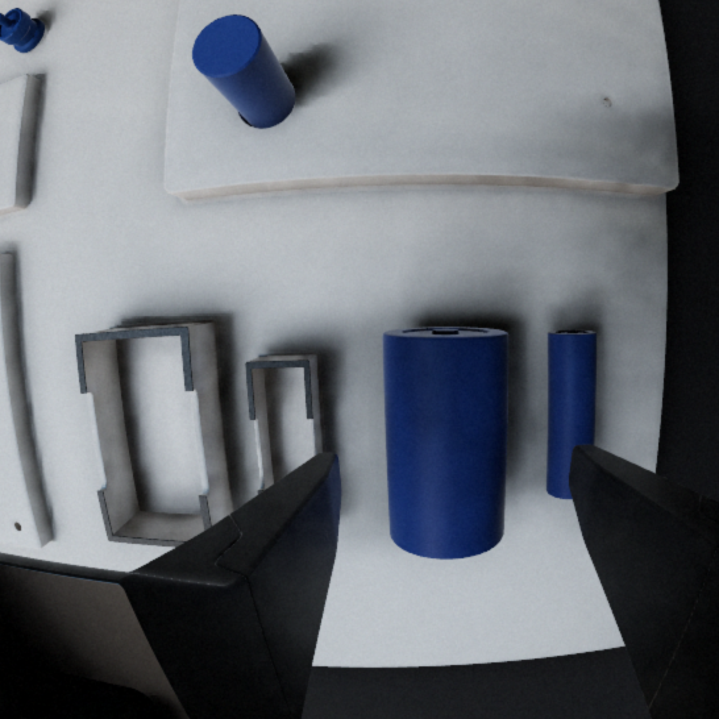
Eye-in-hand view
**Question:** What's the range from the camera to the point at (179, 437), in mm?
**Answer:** 161

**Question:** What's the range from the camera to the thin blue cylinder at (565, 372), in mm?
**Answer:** 134

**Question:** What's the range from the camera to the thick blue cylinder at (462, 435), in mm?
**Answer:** 120

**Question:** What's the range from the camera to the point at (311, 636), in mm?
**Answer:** 80

